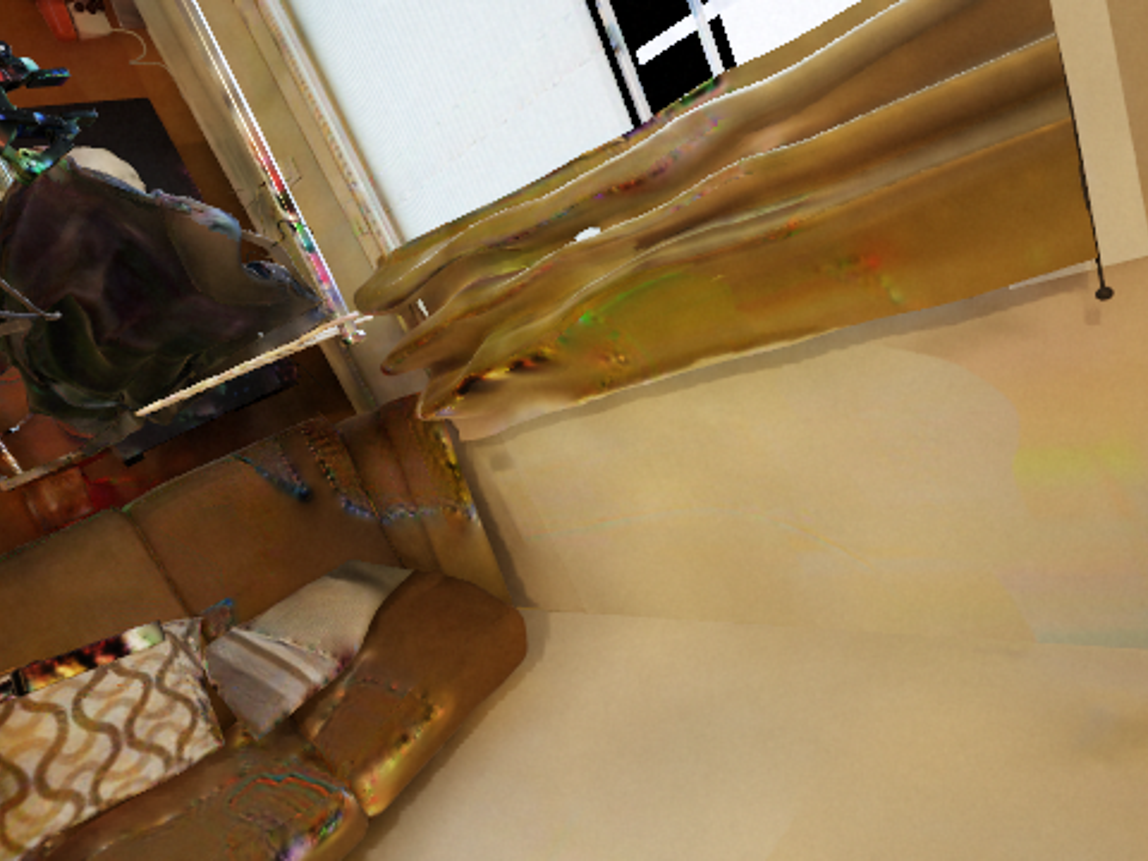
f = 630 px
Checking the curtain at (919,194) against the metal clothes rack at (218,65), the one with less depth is the metal clothes rack.
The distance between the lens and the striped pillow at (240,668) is one hundred sixty-two centimetres.
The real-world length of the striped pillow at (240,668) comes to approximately fifty-seven centimetres.
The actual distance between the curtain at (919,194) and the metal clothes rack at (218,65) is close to one hundred two centimetres.
